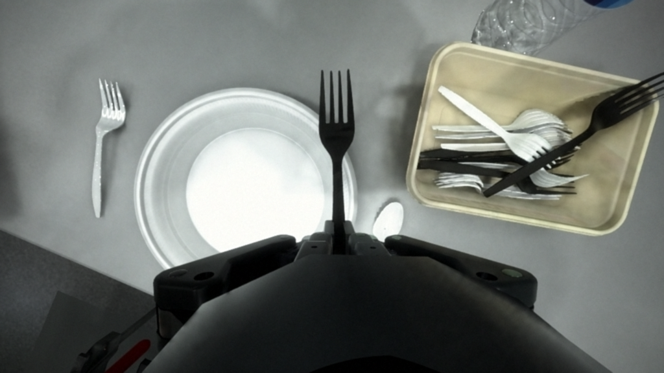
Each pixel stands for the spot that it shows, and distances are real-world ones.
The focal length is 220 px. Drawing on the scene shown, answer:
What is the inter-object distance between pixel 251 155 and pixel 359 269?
23.9 centimetres

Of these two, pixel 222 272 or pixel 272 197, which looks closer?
pixel 222 272

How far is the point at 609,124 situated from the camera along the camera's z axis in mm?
215

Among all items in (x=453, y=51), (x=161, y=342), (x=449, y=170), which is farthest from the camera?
(x=449, y=170)

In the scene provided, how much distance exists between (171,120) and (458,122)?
0.982ft

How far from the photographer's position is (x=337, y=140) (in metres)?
0.167

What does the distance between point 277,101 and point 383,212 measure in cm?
16.4

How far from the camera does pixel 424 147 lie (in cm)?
24.6

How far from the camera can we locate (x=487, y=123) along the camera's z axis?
9.33 inches

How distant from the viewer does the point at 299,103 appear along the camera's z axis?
0.217m

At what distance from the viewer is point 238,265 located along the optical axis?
0.088 m

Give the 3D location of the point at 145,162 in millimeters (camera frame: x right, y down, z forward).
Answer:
(-182, -24, 212)

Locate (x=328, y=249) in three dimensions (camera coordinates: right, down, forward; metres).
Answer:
(-0.001, 0.025, 0.087)

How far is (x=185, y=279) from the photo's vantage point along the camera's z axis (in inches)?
2.74

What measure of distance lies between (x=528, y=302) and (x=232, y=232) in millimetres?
253

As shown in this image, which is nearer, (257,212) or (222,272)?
(222,272)

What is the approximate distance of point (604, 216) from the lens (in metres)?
0.222
